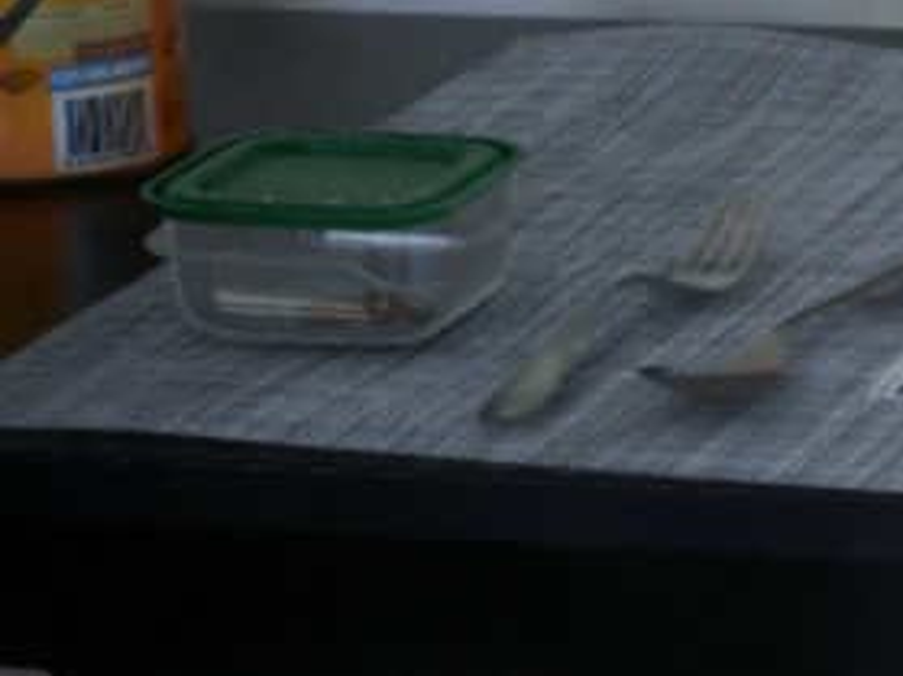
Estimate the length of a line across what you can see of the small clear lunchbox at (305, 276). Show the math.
True span ≈ 9.2 cm
Edges: (175, 293), (510, 250)
Span in the image = √((510 - 175)² + (293 - 250)²) = 338 px
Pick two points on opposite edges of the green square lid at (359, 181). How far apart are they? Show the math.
True span ≈ 9.5 cm
Edges: (152, 181), (504, 181)
Span in the image = 504 - 152 = 352 px
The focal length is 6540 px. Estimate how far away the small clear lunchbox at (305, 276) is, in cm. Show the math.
Depth = focal length × true span / span in the image = 6540 × 9.2 / 338 = 178.0 cm
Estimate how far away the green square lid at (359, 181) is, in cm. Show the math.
Depth = focal length × true span / span in the image = 6540 × 9.5 / 352 = 176.5 cm
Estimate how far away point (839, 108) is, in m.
1.98
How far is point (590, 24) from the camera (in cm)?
211.2
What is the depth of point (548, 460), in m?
1.62
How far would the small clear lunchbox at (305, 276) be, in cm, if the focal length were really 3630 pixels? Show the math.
Depth = focal length × true span / span in the image = 3630 × 9.2 / 338 = 98.8 cm
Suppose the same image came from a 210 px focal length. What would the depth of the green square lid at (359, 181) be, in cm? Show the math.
Depth = focal length × true span / span in the image = 210 × 9.5 / 352 = 5.7 cm
